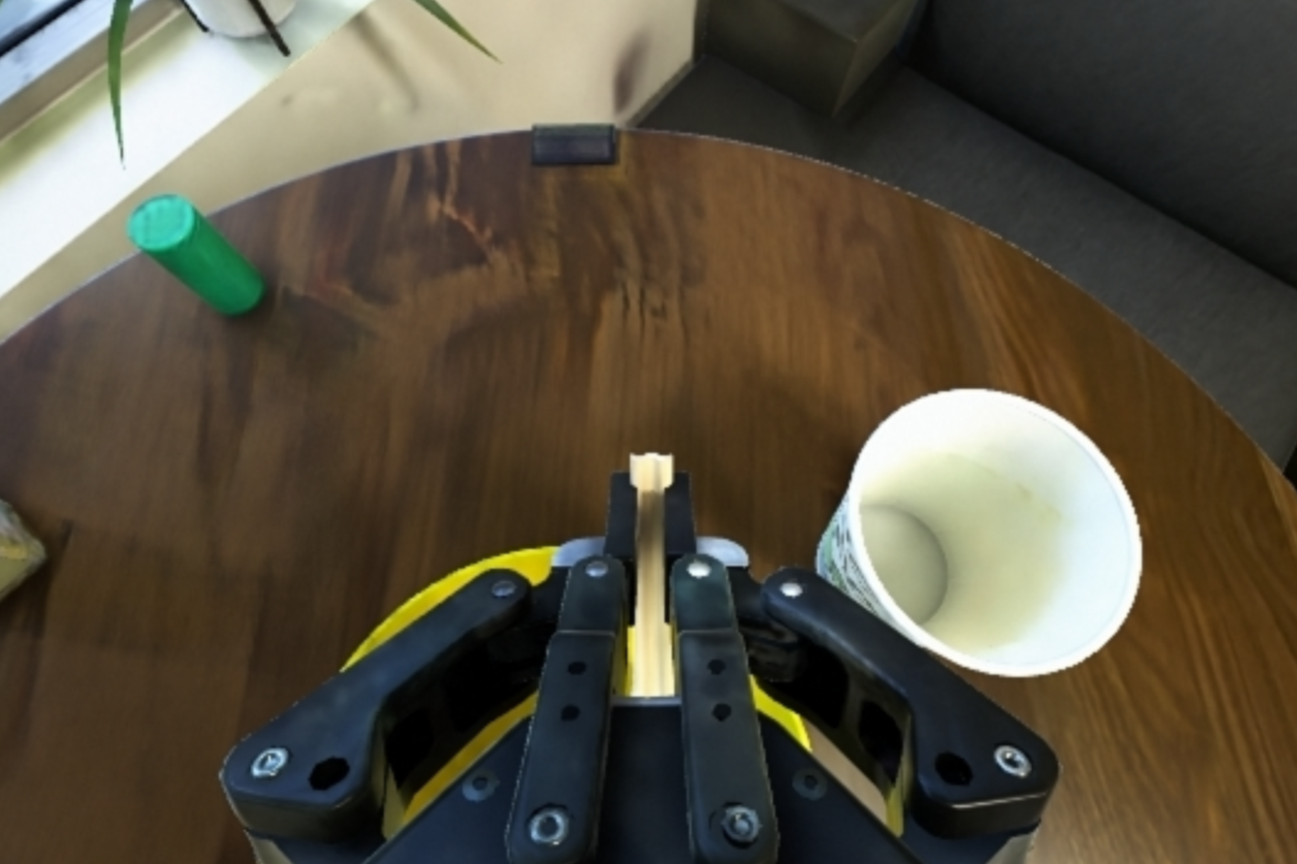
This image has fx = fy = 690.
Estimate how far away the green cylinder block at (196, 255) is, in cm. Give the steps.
Physical size ≈ 2.9 cm
Opposite edges: (174, 278), (218, 234)
Apparent size = √((218 - 174)² + (278 - 234)²) = 62 px
Depth = focal length · physical size / apparent size = 690 · 2.9 / 62 = 32.3 cm
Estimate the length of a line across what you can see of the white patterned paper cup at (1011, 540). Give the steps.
Physical size ≈ 8.9 cm
Opposite edges: (854, 466), (1134, 598)
Apparent size = √((1134 - 854)² + (598 - 466)²) = 310 px
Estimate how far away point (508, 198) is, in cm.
38.7
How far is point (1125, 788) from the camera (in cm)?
29.0
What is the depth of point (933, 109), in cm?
123.5
